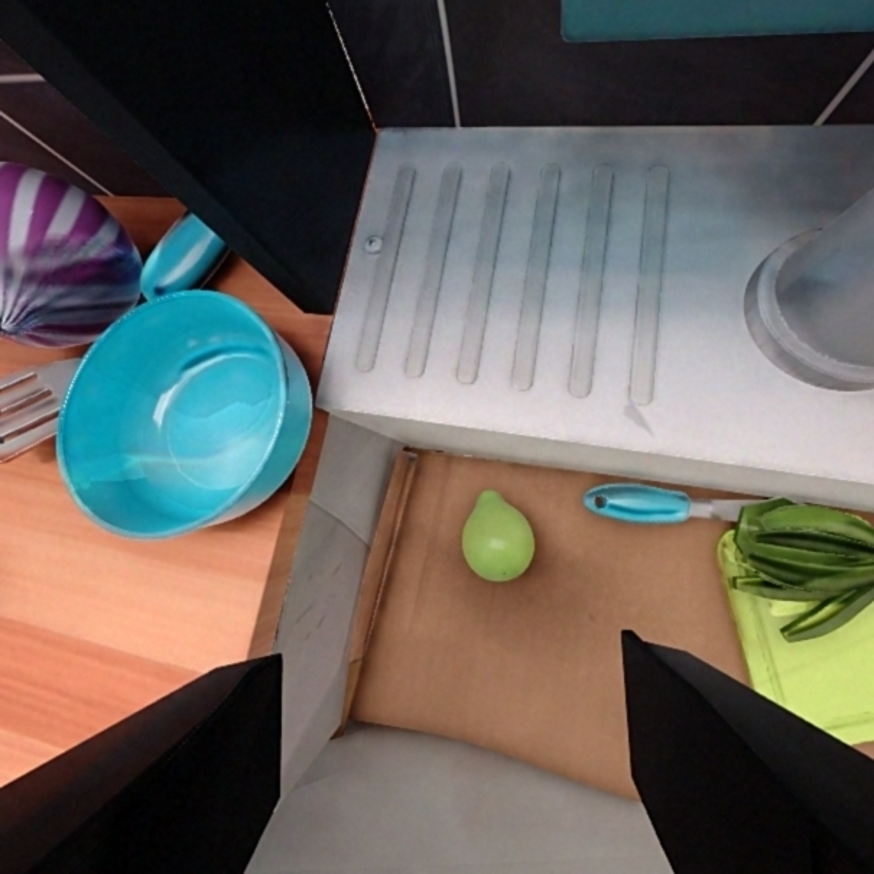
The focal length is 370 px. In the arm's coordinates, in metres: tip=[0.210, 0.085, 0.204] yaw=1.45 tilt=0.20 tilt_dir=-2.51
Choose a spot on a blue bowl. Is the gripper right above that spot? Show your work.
Blue bowl: at (159, 403)
Going straight down, the gripper lands at: (497, 566)
Gap right in the image: about -0.116 m
Gap up in the image: about 0.065 m
Image right, in the arm's axes = (cos(yaw), sin(yaw)) = (cos(1.45), sin(1.45)) = (0.121, 0.993)
Image up, in the arm's axes = (-sin(yaw), cos(yaw)) = (-0.993, 0.121)
Move = gap right * image right + gap up * image up = -0.116 * (0.121, 0.993) + 0.065 * (-0.993, 0.121) = (-0.079, -0.107) m
Target = tip + move = (0.210, 0.085) + (-0.079, -0.107) = (0.131, -0.022) m
Distance to move = sqrt((-0.079)^2 + (-0.107)^2) = 0.133 m
Lined up (within 0.02 m)? 0.133 >= 0.02, so no
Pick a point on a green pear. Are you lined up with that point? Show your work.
Green pear: at (503, 542)
Going straight down, the gripper lands at: (497, 566)
Gap right in the image: about 0.004 m
Gap up in the image: about 0.011 m
Image right, in the arm's axes = (cos(yaw), sin(yaw)) = (cos(1.45), sin(1.45)) = (0.121, 0.993)
Image up, in the arm's axes = (-sin(yaw), cos(yaw)) = (-0.993, 0.121)
Move = gap right * image right + gap up * image up = 0.004 * (0.121, 0.993) + 0.011 * (-0.993, 0.121) = (-0.010, 0.005) m
Target = tip + move = (0.210, 0.085) + (-0.010, 0.005) = (0.200, 0.090) m
Distance to move = sqrt((-0.010)^2 + 0.005^2) = 0.011 m
Lined up (within 0.02 m)? 0.011 < 0.02, so yes
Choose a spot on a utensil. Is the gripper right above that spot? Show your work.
Utensil: at (640, 499)
Going straight down, the gripper lands at: (497, 566)
Gap right in the image: about 0.072 m
Gap up in the image: about 0.031 m
Image right, in the arm's axes = (cos(yaw), sin(yaw)) = (cos(1.45), sin(1.45)) = (0.121, 0.993)
Image up, in the arm's axes = (-sin(yaw), cos(yaw)) = (-0.993, 0.121)
Move = gap right * image right + gap up * image up = 0.072 * (0.121, 0.993) + 0.031 * (-0.993, 0.121) = (-0.022, 0.075) m
Target = tip + move = (0.210, 0.085) + (-0.022, 0.075) = (0.188, 0.160) m
Distance to move = sqrt((-0.022)^2 + 0.075^2) = 0.078 m
Lined up (within 0.02 m)? 0.078 >= 0.02, so no
